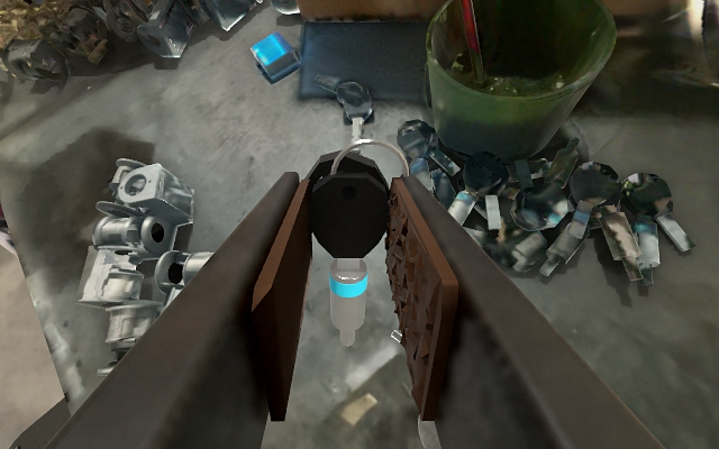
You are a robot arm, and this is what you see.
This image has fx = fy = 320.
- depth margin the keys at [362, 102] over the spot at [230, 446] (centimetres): 20.8
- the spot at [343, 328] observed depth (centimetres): 10.1
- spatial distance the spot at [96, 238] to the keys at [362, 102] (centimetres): 20.1
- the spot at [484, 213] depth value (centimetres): 18.7
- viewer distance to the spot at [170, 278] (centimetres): 19.7
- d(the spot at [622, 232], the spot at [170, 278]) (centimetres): 24.9
